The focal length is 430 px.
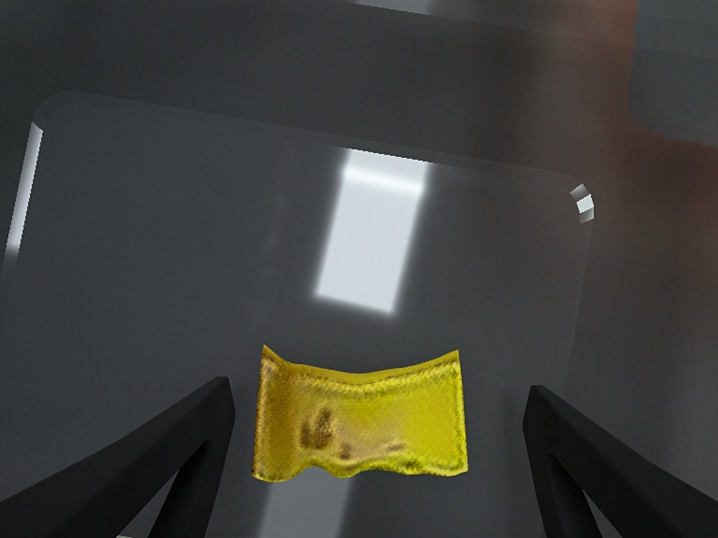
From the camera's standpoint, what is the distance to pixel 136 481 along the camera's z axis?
0.069 metres

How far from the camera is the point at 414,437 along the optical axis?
11.3cm

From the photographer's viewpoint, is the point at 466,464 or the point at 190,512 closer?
the point at 190,512

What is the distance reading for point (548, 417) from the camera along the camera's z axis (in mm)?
91

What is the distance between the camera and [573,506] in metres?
0.087

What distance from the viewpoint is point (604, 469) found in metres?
0.069

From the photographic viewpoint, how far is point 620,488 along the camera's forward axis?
2.57 inches

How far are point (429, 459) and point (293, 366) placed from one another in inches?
1.74

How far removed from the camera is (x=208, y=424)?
9.4 centimetres

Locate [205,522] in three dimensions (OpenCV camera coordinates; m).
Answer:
(-0.034, 0.056, 0.094)

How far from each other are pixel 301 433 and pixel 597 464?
0.069m

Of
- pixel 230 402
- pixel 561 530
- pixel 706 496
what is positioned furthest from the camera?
pixel 230 402

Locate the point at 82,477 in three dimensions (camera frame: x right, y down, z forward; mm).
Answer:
(-41, 31, 63)

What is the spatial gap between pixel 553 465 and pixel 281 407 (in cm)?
6.6

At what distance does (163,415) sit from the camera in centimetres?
8.4

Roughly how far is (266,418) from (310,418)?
0.041 ft

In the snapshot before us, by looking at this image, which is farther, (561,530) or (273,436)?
(273,436)
